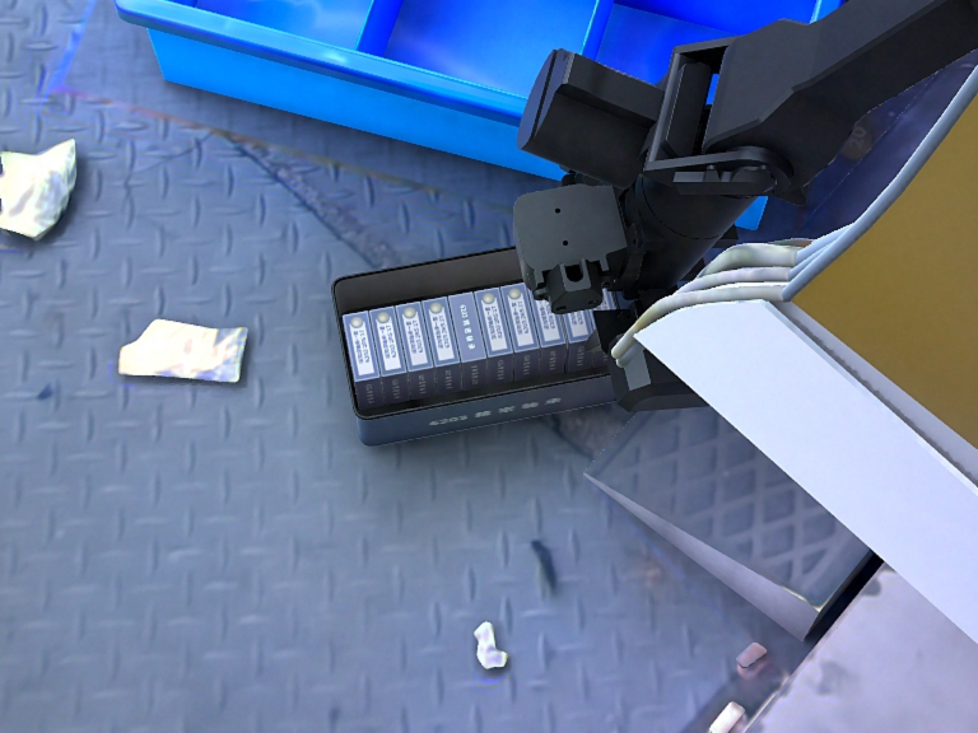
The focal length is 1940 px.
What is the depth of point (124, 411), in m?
1.205
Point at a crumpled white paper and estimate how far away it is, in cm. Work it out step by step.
Position in the image: (32, 208)
Edge pixels: (38, 153), (38, 240)
Size in pixels = 240 − 153 = 87 px
Actual size ≈ 5.9 cm
Depth = focal length × actual size / size in pixels = 1940 × 5.9 / 87 = 131.6 cm
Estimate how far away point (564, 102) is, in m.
0.982
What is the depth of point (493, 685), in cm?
113.7
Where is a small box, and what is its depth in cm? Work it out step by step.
Position in the image: (512, 303)
Edge pixels: (514, 283), (528, 377)
Size in pixels = √((528 − 514)² + (377 − 283)²) = 95 px
Actual size ≈ 6.2 cm
Depth = focal length × actual size / size in pixels = 1940 × 6.2 / 95 = 126.6 cm
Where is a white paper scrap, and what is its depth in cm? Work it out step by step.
Position in the image: (213, 353)
Edge pixels: (126, 345), (242, 355)
Size in pixels = √((242 − 126)² + (355 − 345)²) = 116 px
Actual size ≈ 7.4 cm
Depth = focal length × actual size / size in pixels = 1940 × 7.4 / 116 = 123.8 cm
